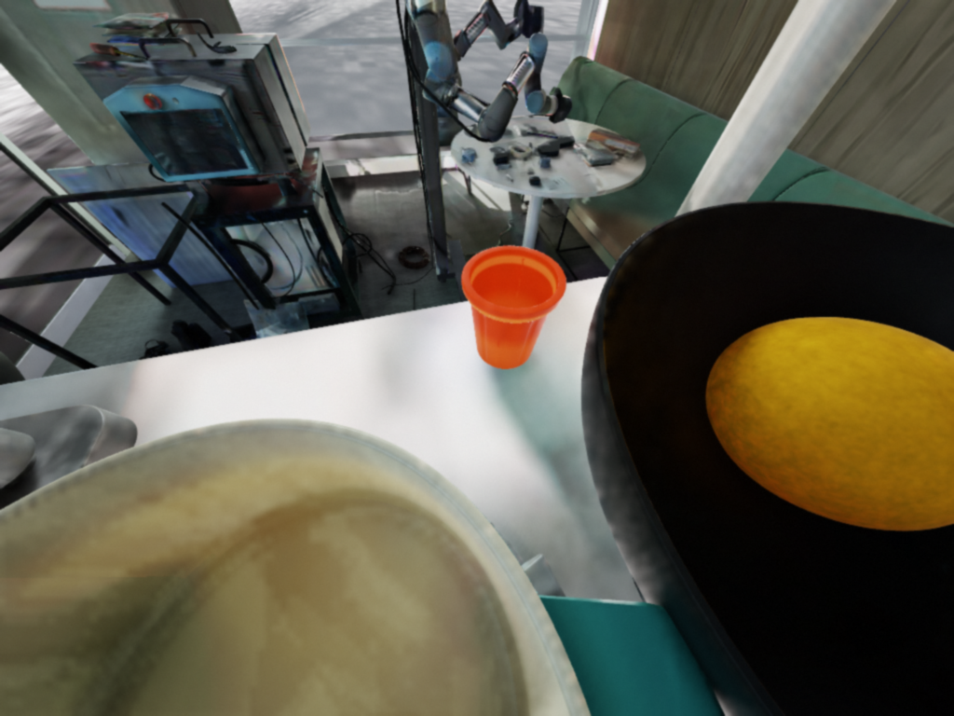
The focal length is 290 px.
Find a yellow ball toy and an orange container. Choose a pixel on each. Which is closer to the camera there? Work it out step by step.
Yellow ball toy: pixel (844, 456), depth ≈ 7.5 cm
Orange container: pixel (505, 282), depth ≈ 16.7 cm
Compare the depths: 7.5 < 16.7
Closer to the camera: yellow ball toy
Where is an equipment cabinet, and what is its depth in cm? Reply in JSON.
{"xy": [241, 134], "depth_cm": 91.0}
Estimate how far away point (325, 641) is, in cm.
8.5
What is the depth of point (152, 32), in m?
0.98
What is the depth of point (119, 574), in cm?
7.4
